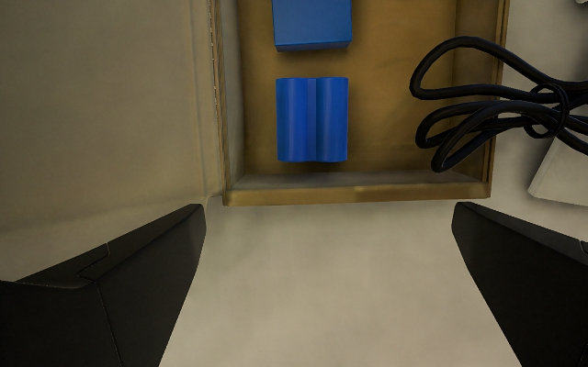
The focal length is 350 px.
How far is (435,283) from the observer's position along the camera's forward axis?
21.4 cm

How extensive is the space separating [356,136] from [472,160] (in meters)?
0.060

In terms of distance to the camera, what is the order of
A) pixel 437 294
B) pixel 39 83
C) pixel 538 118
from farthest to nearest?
pixel 437 294, pixel 538 118, pixel 39 83

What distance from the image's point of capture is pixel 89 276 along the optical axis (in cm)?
6.3

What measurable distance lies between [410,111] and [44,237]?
0.575ft

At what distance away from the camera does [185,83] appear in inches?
5.57

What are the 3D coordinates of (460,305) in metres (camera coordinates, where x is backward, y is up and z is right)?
(-0.217, -0.077, 0.105)

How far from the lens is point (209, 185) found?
0.155 meters

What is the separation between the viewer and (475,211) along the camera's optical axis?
9.7 centimetres

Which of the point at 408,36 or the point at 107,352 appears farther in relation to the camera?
the point at 408,36

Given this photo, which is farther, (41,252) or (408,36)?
(408,36)

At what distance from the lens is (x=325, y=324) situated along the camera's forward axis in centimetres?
22.2

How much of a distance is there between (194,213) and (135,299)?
33mm

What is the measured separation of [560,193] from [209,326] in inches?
8.78

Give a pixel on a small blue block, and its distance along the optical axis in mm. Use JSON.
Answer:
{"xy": [315, 115], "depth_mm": 161}

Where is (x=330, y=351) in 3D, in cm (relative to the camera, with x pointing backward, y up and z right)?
(-22.7, -11.1, 2.4)

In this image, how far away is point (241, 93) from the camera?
0.187 meters

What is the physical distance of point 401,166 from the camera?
197 mm
